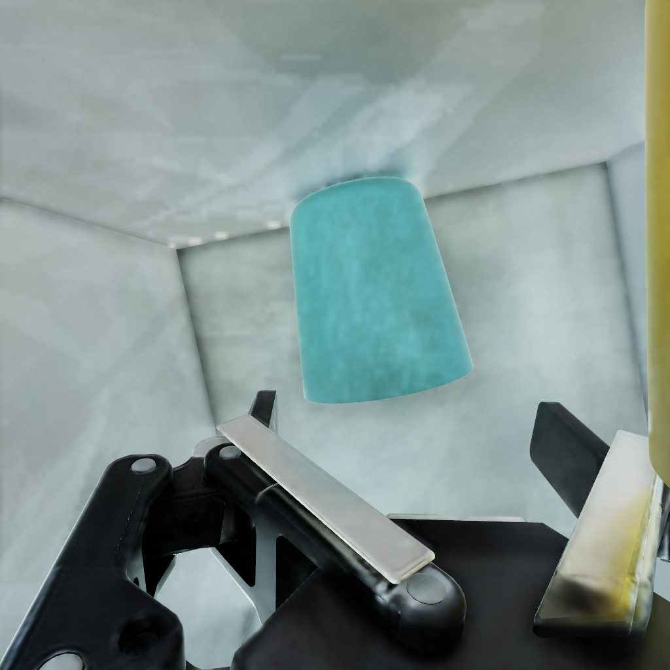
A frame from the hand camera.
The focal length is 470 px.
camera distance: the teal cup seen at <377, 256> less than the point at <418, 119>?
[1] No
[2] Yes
1
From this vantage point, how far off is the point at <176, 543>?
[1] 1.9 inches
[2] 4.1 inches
2
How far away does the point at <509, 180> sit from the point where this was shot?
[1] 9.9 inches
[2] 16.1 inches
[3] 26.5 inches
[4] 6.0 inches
1
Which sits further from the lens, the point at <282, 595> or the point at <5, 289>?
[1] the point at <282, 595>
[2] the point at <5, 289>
2
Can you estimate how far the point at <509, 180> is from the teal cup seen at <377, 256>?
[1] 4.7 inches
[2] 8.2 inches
1
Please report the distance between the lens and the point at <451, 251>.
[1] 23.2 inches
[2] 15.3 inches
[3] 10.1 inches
3
